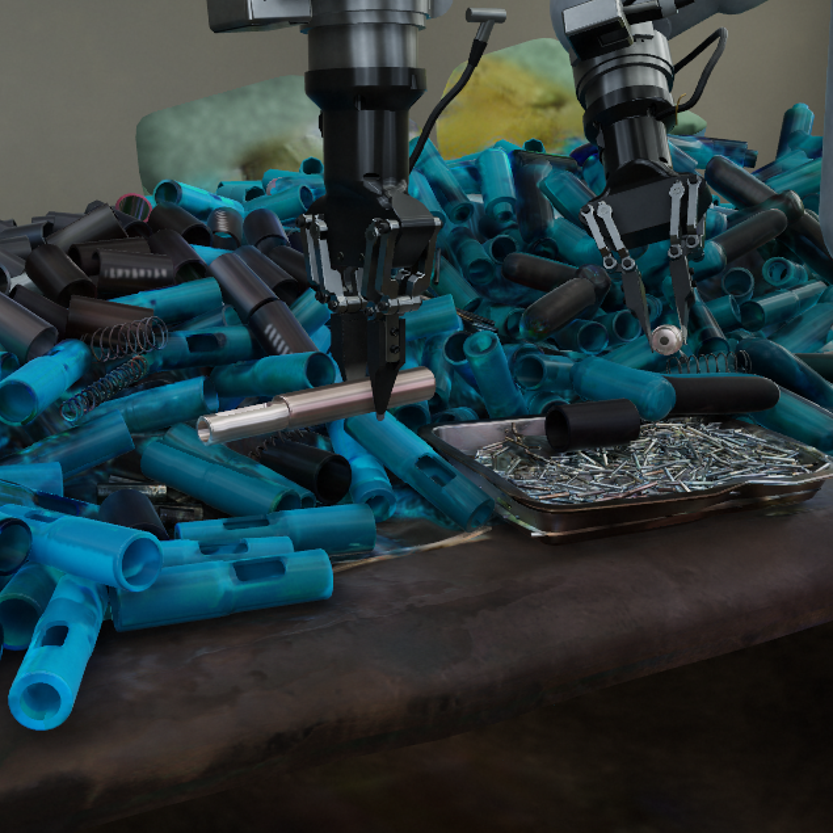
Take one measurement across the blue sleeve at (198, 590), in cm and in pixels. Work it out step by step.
True span ~ 11.9 cm
Edge pixels: (110, 604), (331, 571)
Apparent span = sqrt((331 - 110)**2 + (604 - 571)**2) = 223 px
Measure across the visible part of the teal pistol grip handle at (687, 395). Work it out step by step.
True span ~ 15.5 cm
Edge pixels: (571, 382), (774, 406)
Apparent span = sqrt((774 - 571)**2 + (406 - 382)**2) = 204 px
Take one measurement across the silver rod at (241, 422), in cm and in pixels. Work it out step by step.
True span ~ 5.3 cm
Edge pixels: (196, 432), (288, 413)
Apparent span = sqrt((288 - 196)**2 + (432 - 413)**2) = 94 px
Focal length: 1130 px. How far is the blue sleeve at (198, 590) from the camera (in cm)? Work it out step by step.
Depth = focal length * true span / apparent span = 1130 * 11.9 / 223 = 60.3 cm
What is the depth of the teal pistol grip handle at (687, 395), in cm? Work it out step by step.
Depth = focal length * true span / apparent span = 1130 * 15.5 / 204 = 85.9 cm
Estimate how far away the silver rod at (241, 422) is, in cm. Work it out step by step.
Depth = focal length * true span / apparent span = 1130 * 5.3 / 94 = 63.7 cm
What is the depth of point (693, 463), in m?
0.812
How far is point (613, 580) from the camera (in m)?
0.670
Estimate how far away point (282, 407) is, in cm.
63.3
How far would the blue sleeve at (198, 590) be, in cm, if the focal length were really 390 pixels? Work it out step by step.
Depth = focal length * true span / apparent span = 390 * 11.9 / 223 = 20.8 cm
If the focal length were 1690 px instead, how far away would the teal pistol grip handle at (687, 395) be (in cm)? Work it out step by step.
Depth = focal length * true span / apparent span = 1690 * 15.5 / 204 = 128.4 cm
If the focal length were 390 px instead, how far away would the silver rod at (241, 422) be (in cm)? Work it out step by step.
Depth = focal length * true span / apparent span = 390 * 5.3 / 94 = 22.0 cm
